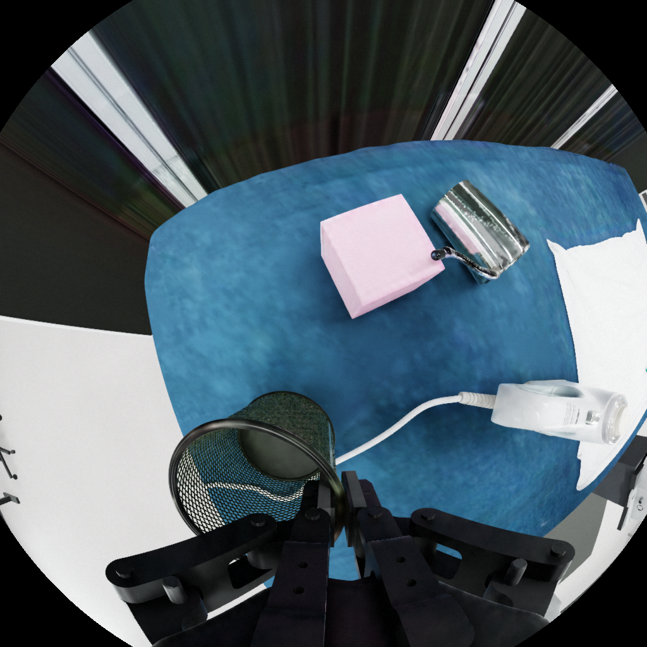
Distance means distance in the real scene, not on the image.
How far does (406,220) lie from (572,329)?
290mm

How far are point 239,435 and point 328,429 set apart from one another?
77 millimetres

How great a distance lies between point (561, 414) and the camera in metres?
0.135

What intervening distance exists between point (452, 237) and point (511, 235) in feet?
0.190

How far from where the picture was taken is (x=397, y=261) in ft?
0.567

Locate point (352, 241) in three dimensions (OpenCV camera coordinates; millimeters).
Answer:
(21, -57, 174)

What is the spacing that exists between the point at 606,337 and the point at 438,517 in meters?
0.439

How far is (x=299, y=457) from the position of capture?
0.614 ft

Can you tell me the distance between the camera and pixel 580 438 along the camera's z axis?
16.1 centimetres

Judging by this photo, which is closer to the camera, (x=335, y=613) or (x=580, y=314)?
(x=335, y=613)

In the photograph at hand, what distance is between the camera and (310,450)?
0.310 ft

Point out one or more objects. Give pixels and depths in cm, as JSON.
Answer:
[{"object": "silver metal cup", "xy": [462, 226], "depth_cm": 19.9}, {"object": "black mesh pen holder", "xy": [284, 447], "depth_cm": 18.8}, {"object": "white handheld steamer", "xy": [589, 411], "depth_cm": 13.6}, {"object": "pink cube", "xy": [374, 253], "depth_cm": 17.3}]

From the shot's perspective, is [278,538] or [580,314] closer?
[278,538]

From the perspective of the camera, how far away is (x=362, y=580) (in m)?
0.042

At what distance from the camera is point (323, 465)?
0.094 m

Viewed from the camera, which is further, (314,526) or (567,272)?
(567,272)

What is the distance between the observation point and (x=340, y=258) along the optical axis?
173 mm

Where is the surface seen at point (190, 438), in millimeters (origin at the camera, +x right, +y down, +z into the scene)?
(-58, 50, 96)
